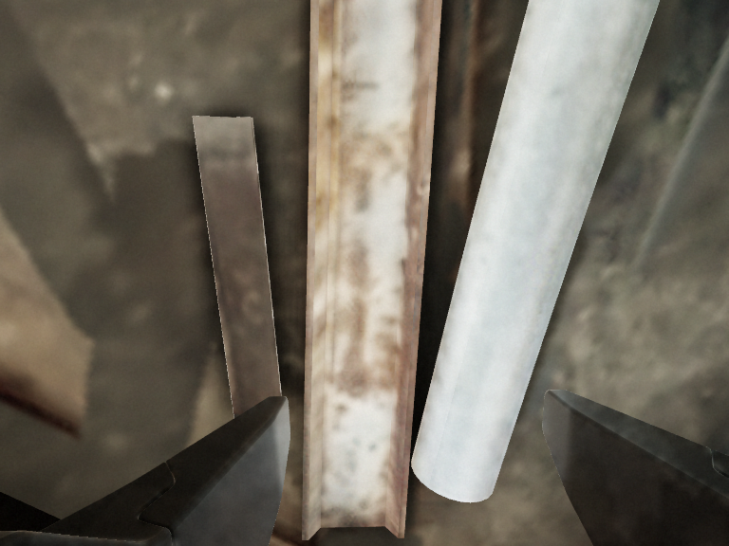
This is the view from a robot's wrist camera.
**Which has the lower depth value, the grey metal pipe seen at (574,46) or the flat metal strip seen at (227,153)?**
The grey metal pipe

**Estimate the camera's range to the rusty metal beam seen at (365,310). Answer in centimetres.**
About 18.5 centimeters

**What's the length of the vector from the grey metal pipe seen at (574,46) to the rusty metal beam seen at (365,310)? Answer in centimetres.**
About 10.8 centimeters

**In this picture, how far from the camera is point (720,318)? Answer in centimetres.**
About 19.8 centimeters

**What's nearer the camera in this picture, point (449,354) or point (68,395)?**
Point (449,354)

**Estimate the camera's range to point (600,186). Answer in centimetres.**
About 18.4 centimeters

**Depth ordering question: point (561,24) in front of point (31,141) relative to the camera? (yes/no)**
Yes

